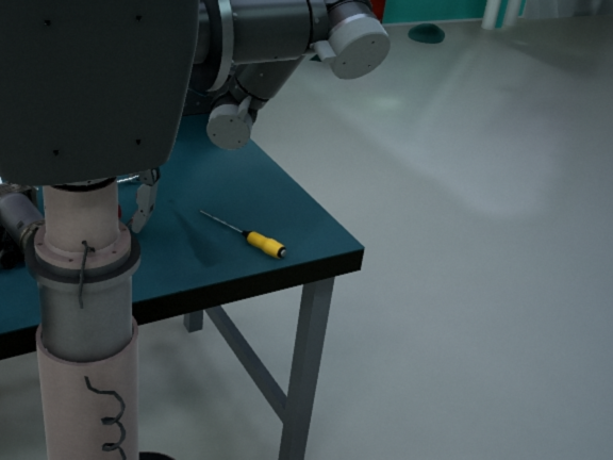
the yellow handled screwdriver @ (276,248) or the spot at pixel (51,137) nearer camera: The spot at pixel (51,137)
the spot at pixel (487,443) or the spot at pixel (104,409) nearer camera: The spot at pixel (104,409)
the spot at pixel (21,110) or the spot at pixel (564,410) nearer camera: The spot at pixel (21,110)
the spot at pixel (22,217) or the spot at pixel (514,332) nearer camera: The spot at pixel (22,217)
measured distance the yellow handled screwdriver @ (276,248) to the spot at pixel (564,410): 4.4 ft
